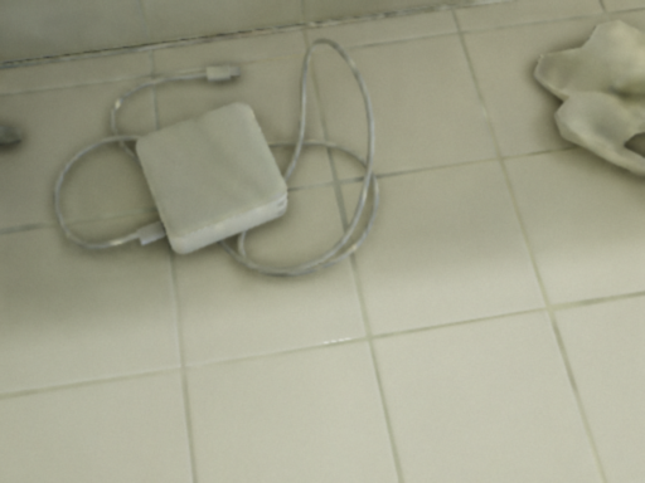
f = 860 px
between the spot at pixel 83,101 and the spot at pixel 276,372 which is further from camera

The spot at pixel 83,101

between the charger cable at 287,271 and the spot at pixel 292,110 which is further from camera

The spot at pixel 292,110

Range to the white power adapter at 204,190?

Around 52.0 centimeters

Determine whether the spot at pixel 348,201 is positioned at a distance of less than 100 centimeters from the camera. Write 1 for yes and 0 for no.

1

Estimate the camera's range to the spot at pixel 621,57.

Around 57.3 centimeters

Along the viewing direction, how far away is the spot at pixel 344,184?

Around 56.2 centimeters

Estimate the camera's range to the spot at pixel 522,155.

Around 57.3 centimeters

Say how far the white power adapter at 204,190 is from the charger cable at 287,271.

Around 7.1 centimeters

